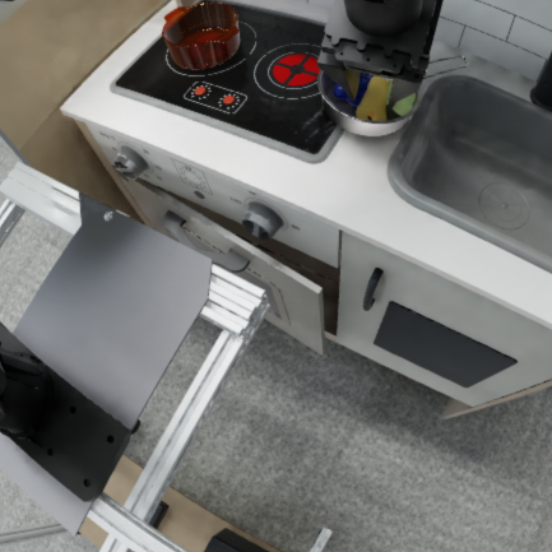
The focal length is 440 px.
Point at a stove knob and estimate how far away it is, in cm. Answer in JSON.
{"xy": [256, 216], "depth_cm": 42.1}
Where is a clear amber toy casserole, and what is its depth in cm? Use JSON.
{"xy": [194, 29], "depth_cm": 46.0}
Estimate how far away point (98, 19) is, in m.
0.424
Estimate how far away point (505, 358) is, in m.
0.456
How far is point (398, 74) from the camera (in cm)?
30.7
